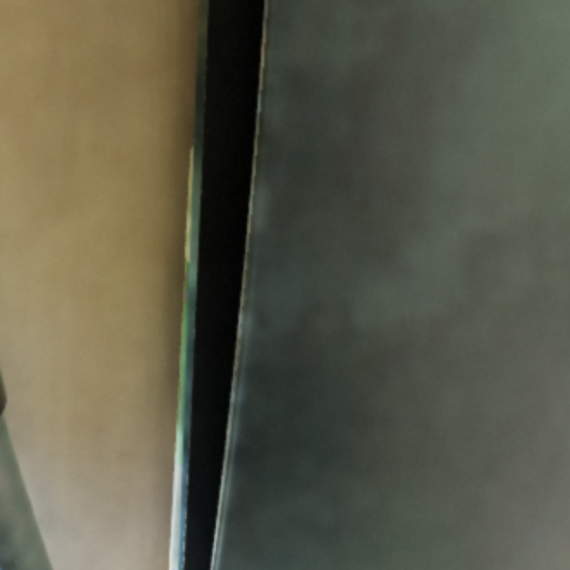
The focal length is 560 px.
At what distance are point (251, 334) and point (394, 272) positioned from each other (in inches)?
0.75

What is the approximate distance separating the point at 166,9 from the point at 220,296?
3.9 cm

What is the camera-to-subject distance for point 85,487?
0.353ft

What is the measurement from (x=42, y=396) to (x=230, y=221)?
2.13 inches

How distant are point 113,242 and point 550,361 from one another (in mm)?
67

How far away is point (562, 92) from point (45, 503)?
0.398ft

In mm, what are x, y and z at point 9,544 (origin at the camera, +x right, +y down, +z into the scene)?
(-23, 21, 40)

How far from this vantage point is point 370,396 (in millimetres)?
76

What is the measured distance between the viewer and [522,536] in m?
0.097

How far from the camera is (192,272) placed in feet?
0.233

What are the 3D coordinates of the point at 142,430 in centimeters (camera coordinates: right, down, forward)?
(-2.7, 2.7, 10.1)

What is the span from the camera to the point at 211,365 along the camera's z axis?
7.7 cm

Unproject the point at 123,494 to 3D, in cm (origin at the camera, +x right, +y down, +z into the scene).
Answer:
(-3.4, 4.4, 11.0)

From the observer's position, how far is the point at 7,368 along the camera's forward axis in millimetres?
91

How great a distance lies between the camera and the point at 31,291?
3.33 inches

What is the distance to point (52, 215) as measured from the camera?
79mm

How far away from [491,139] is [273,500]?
0.061 metres

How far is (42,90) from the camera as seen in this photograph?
0.070 metres
